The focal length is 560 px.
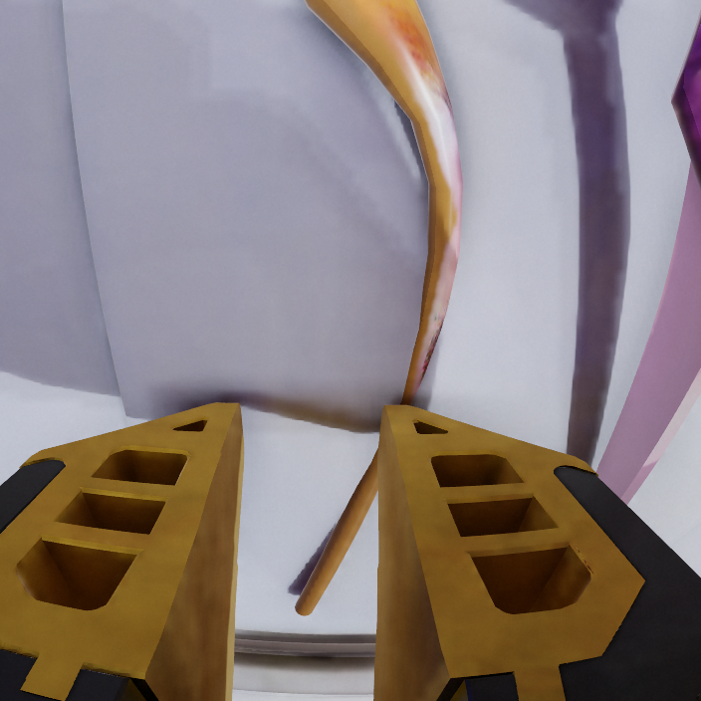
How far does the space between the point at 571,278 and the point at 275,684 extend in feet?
0.486

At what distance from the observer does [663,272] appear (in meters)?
0.087

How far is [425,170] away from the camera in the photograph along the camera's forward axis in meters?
0.072

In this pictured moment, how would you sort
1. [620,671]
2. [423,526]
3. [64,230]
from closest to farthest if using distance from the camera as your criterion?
[620,671], [423,526], [64,230]

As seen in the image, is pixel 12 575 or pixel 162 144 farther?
pixel 162 144

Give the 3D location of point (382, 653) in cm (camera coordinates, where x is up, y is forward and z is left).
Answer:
(-4.4, 7.4, -0.6)

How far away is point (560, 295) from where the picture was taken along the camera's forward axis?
89 millimetres

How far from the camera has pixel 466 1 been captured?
2.38 inches

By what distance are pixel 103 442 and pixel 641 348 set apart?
0.094 meters

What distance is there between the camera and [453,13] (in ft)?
0.201

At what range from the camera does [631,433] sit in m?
0.093

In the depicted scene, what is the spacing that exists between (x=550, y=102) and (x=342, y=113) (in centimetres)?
3.0

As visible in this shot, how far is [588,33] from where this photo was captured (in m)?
0.063

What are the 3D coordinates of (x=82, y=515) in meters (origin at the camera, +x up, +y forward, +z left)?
(-0.021, 0.059, 0.031)

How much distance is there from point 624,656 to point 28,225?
9.6 cm

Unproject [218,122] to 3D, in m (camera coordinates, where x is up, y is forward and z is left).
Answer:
(0.030, 0.068, 0.017)

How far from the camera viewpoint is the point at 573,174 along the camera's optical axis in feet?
0.249

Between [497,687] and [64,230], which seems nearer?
[497,687]

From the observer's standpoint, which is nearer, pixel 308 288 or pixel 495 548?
pixel 495 548

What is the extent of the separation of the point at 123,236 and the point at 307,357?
0.036 m

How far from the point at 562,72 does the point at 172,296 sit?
6.7 cm

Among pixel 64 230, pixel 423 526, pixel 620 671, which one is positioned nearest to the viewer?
pixel 620 671

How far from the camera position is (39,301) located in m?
0.088
